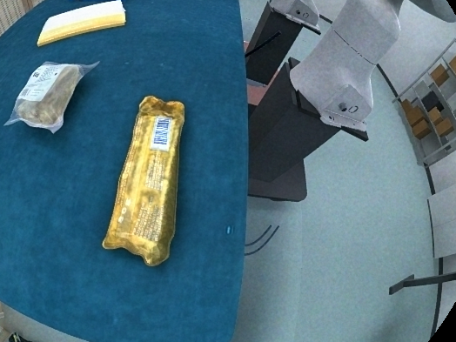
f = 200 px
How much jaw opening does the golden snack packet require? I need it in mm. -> 59
